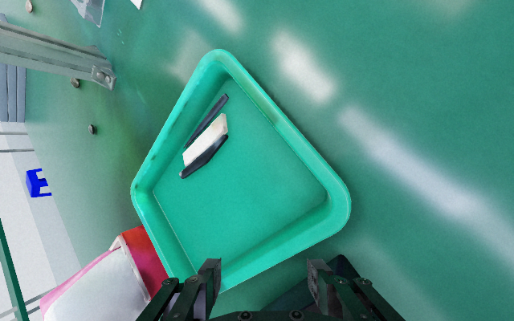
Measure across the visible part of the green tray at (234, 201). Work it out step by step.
True size ≈ 20.3 cm
Opposite edges: (164, 124), (283, 260)
Apparent size = √((283 - 164)² + (260 - 124)²) = 181 px
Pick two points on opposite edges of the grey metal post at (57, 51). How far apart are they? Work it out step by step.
True size ≈ 5.7 cm
Opposite edges: (52, 73), (61, 40)
Apparent size = √((61 - 52)² + (73 - 40)²) = 34 px
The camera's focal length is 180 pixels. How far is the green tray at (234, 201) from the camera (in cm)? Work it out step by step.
Depth = focal length × true size / apparent size = 180 × 20.3 / 181 = 20.2 cm
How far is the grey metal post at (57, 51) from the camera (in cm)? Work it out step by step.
Depth = focal length × true size / apparent size = 180 × 5.7 / 34 = 30.2 cm
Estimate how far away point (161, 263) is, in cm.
30.9
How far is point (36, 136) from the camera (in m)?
0.688
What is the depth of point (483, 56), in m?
0.108
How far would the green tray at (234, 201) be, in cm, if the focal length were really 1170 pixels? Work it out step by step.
Depth = focal length × true size / apparent size = 1170 × 20.3 / 181 = 131.2 cm
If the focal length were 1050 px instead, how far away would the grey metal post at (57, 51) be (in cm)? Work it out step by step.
Depth = focal length × true size / apparent size = 1050 × 5.7 / 34 = 176.0 cm
